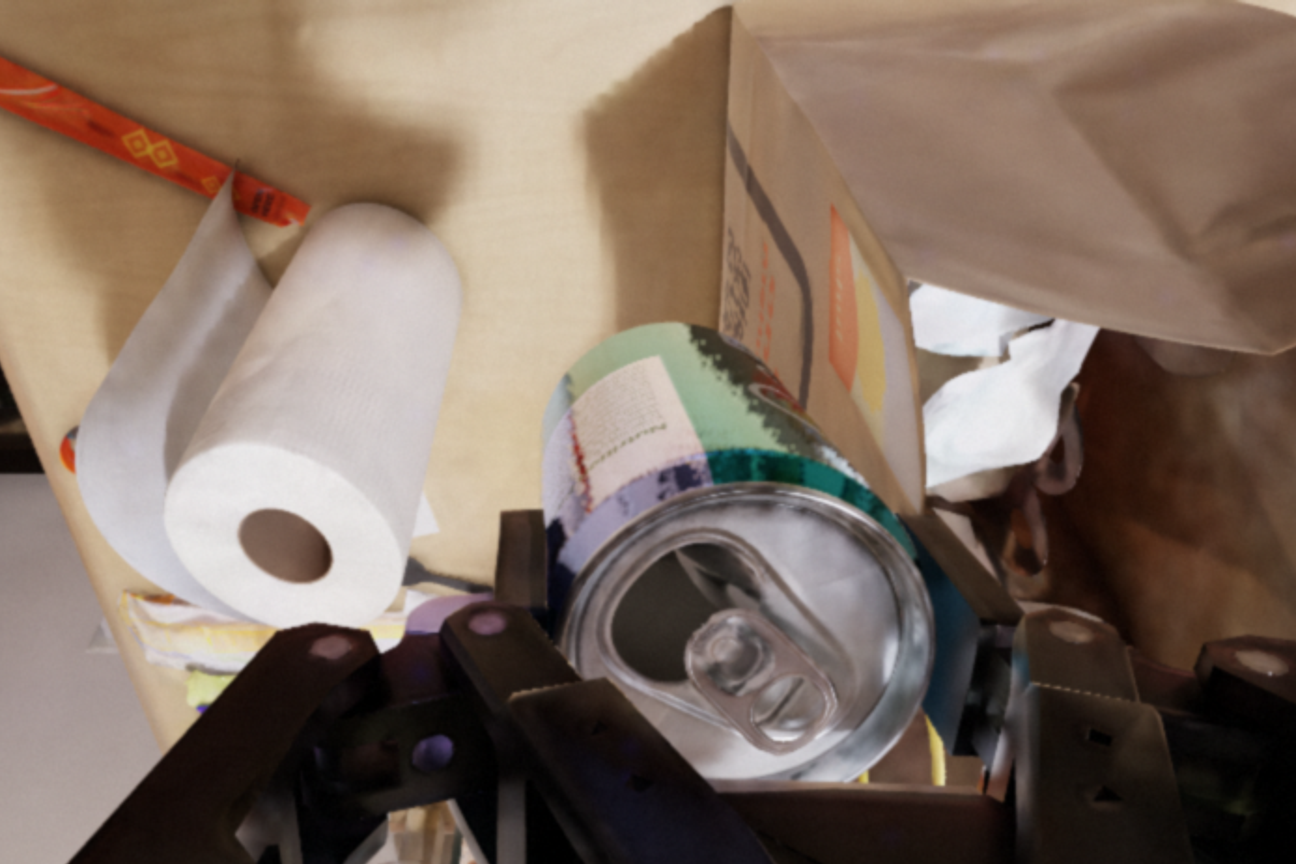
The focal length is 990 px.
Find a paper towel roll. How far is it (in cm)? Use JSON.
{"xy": [264, 480], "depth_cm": 43.2}
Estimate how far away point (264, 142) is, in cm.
61.7
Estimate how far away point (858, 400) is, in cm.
34.0
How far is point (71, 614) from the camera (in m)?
1.400
